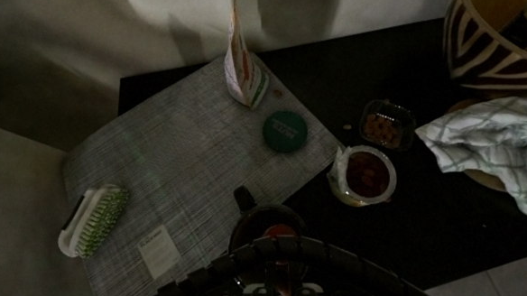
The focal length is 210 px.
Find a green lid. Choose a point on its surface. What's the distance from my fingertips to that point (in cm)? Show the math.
Where the fingertips would meet: at (282, 276), depth ≈ 15.7 cm
Green lid: at (289, 134), depth ≈ 39.9 cm
Forward = object depth - fingertip depth = 39.9 - 15.7 = 24.2 cm
Right of the fingertips ≈ 1.8 cm
Down from the fingertips ≈ -10.4 cm
Total distance = sqrt(forward^2 + right^2 + down^2) = sqrt(24.2^2 + 1.8^2 + (-10.4)^2) = 26.4 cm
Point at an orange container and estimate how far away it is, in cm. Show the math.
Position in the image: (337, 172)
Edge pixels: (326, 175), (396, 175)
Size in pixels = 396 - 326 = 70 px
True size ≈ 10.1 cm
Depth = focal length * true size / size in pixels = 210 * 10.1 / 70 = 30.3 cm
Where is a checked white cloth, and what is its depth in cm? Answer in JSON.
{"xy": [512, 134], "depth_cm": 34.3}
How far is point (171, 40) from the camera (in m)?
0.422
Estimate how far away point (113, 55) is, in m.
0.424
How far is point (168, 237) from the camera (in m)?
0.336
